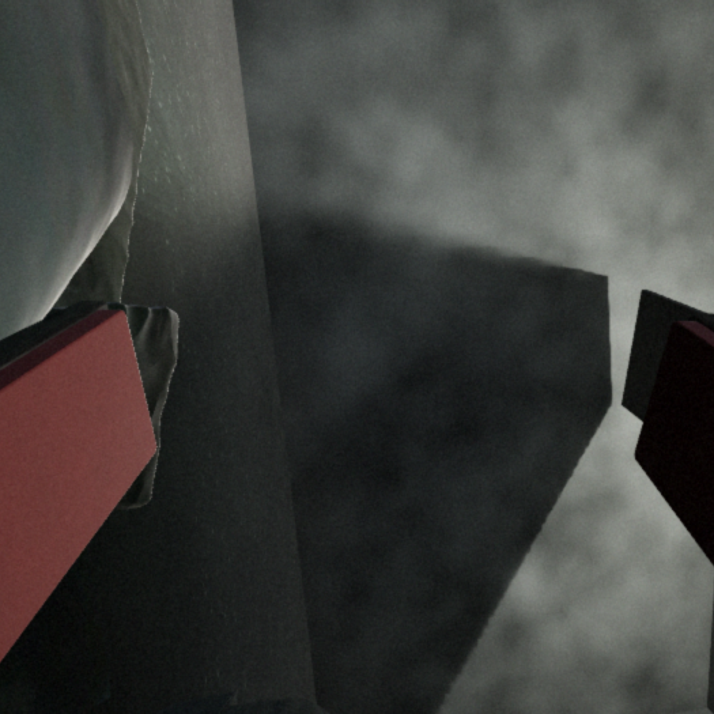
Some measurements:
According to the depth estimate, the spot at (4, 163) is 14.5 centimetres from the camera.
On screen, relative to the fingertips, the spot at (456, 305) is higher.
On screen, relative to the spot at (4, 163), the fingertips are lower.
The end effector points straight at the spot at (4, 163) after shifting 11.3 centimetres to the left and 2.6 centimetres up.
